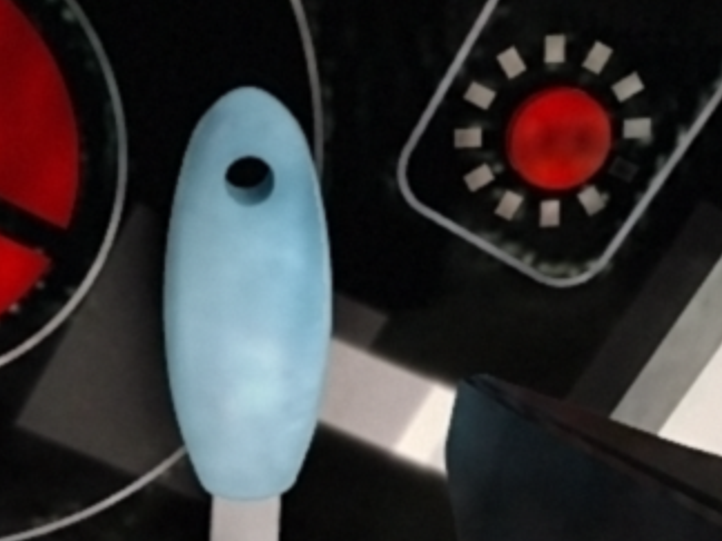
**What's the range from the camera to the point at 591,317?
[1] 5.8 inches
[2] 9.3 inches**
1

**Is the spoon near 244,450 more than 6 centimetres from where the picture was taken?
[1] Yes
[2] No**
1

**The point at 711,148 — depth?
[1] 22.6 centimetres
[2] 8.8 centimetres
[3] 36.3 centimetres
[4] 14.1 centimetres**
4

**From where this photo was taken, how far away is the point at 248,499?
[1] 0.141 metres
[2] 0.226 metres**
1

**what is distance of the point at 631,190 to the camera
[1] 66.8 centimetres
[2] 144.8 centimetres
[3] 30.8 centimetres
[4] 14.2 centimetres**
4

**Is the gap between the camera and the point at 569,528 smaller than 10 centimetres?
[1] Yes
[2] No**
1

